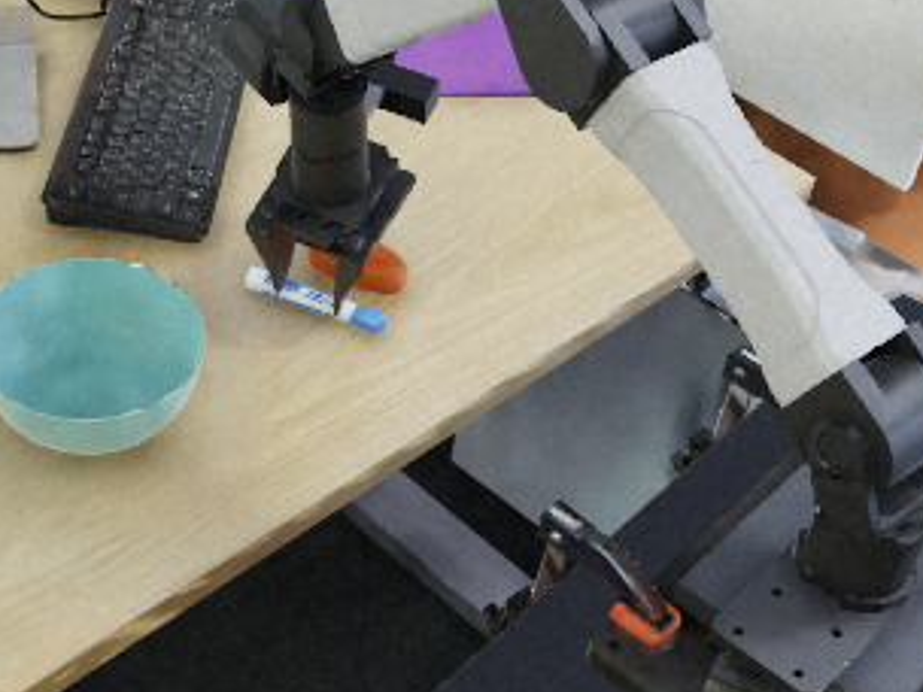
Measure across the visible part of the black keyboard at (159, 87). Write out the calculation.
Real span ≈ 14.2 cm
Edges: (85, 69), (239, 107)
Apparent span = √((239 − 85)² + (107 − 69)²) = 159 px
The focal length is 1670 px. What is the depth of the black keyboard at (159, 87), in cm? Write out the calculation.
Depth = focal length × real span ÷ apparent span = 1670 × 14.2 ÷ 159 = 149.1 cm
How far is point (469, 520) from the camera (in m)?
2.25
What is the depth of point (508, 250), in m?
1.42
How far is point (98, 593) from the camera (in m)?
1.14
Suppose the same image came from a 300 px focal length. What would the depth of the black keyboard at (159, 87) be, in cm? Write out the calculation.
Depth = focal length × real span ÷ apparent span = 300 × 14.2 ÷ 159 = 26.8 cm
